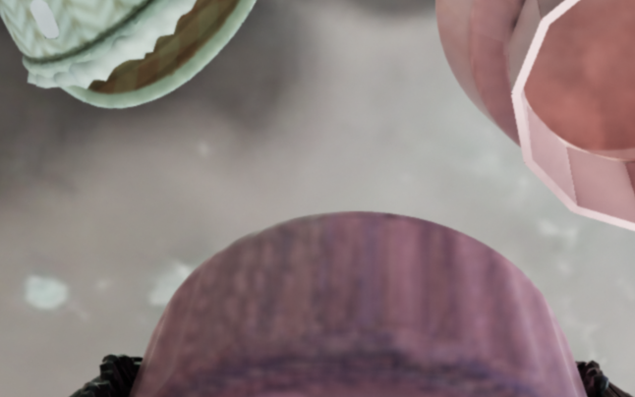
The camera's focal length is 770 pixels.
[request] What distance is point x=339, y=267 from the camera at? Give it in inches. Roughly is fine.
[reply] 3 in or so.
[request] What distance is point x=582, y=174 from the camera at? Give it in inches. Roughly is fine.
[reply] 5 in or so.
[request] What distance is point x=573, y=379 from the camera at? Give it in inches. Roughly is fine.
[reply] 3 in or so.
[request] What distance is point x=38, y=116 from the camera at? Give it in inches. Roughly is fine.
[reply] 12 in or so.
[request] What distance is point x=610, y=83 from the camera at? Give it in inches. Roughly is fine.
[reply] 8 in or so.
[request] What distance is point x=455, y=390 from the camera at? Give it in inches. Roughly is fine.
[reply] 3 in or so.
